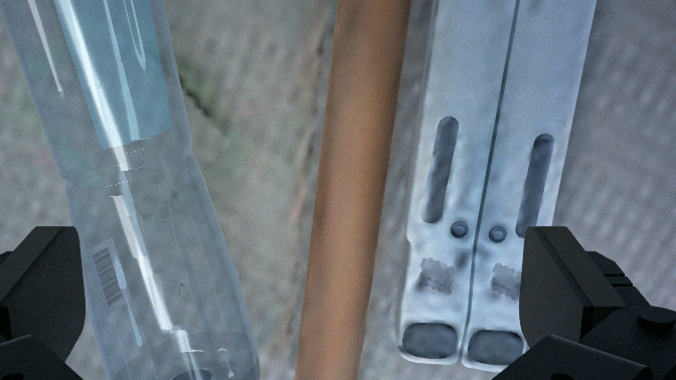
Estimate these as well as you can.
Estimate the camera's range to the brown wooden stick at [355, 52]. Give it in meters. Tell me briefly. In camera coordinates, the brown wooden stick at [355, 52] has a depth of 0.324 meters.
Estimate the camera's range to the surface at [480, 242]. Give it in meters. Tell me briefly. In camera coordinates, the surface at [480, 242] has a depth of 0.361 meters.
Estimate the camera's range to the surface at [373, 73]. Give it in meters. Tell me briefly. In camera coordinates, the surface at [373, 73] has a depth of 0.326 meters.
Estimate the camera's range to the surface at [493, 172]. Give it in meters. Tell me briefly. In camera coordinates, the surface at [493, 172] has a depth of 0.352 meters.
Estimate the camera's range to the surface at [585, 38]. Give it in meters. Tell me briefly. In camera coordinates, the surface at [585, 38] has a depth of 0.335 meters.
